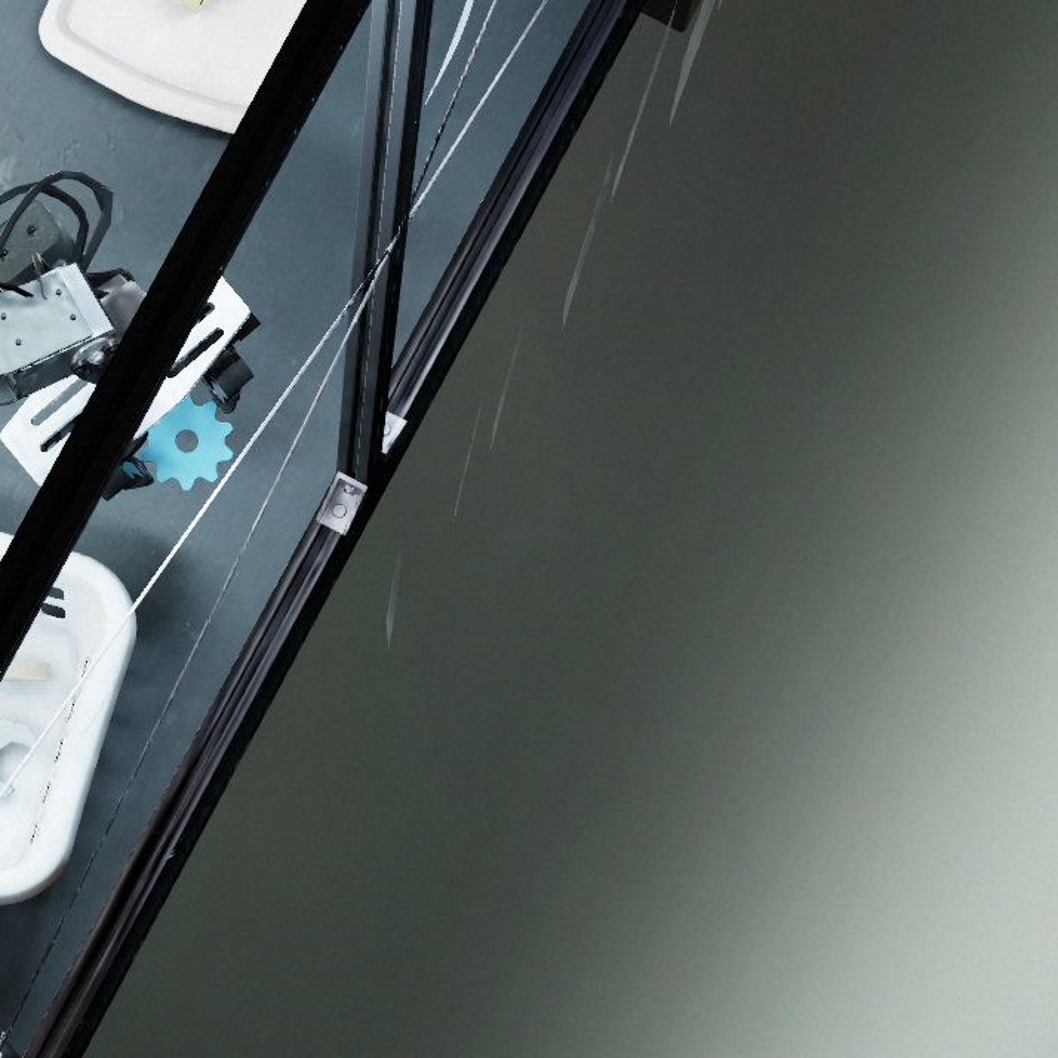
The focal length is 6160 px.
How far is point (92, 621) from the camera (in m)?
3.495
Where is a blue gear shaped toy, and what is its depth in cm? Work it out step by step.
Pixel: (202, 427)
Opposite edges: (156, 478), (219, 422)
Apparent span = sqrt((219 - 156)^2 + (478 - 422)^2) = 84 px
True span ≈ 4.8 cm
Distance = focal length * true span / apparent span = 6160 * 4.8 / 84 = 352.0 cm
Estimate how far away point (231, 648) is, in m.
3.563
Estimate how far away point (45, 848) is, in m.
3.422
